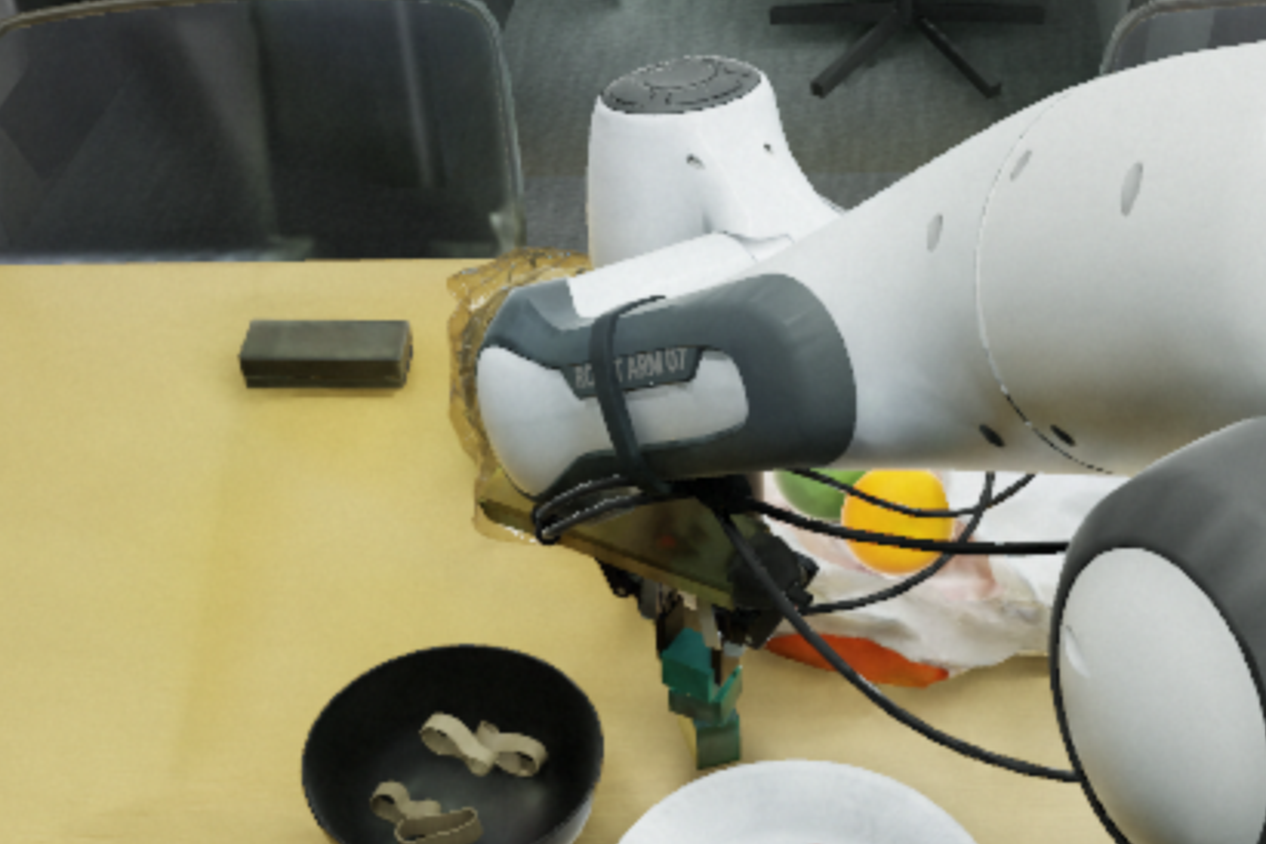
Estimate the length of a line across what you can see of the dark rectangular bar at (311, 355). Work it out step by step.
Actual size ≈ 13.3 cm
Opposite edges: (237, 355), (412, 355)
Size in the image = 412 - 237 = 175 px
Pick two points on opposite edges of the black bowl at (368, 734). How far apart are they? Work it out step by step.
Actual size ≈ 16.8 cm
Opposite edges: (302, 776), (599, 776)
Size in the image = 599 - 302 = 297 px
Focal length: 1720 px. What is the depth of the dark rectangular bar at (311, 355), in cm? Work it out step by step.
Depth = focal length * actual size / size in the image = 1720 * 13.3 / 175 = 130.7 cm
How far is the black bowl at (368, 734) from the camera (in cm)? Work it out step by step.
Depth = focal length * actual size / size in the image = 1720 * 16.8 / 297 = 97.3 cm
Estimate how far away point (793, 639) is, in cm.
107.7
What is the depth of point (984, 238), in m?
0.45
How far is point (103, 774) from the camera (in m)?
1.05
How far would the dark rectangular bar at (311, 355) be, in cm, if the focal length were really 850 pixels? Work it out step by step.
Depth = focal length * actual size / size in the image = 850 * 13.3 / 175 = 64.6 cm
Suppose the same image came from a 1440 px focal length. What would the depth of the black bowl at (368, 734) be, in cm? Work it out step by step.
Depth = focal length * actual size / size in the image = 1440 * 16.8 / 297 = 81.5 cm
